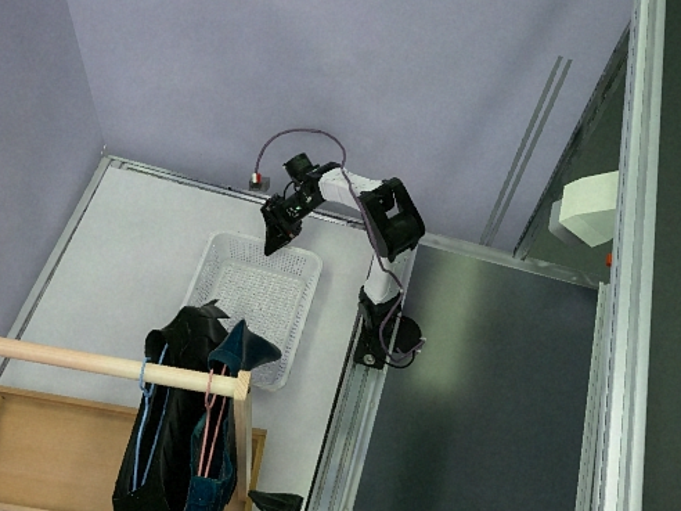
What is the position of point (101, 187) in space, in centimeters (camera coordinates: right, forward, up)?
(-59.1, 203.4, 16.8)

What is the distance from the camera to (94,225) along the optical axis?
197.8cm

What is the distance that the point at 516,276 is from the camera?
6.564 ft

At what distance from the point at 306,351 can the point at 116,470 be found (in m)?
0.476

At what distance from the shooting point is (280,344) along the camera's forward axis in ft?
6.081

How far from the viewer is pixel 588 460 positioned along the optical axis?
1.788 meters

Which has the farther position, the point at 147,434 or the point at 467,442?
the point at 467,442

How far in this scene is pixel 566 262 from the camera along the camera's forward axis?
296.6 cm

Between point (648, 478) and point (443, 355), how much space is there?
111.0cm

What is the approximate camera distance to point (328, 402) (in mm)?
1796

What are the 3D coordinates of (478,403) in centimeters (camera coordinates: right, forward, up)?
(30.3, 182.3, -32.6)

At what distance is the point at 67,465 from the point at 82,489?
0.060 m

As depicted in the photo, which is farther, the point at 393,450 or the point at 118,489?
the point at 393,450

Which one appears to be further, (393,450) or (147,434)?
(393,450)

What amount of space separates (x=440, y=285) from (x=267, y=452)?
1.875ft

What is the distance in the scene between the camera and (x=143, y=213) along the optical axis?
2005 mm

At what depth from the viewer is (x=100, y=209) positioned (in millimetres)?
2001
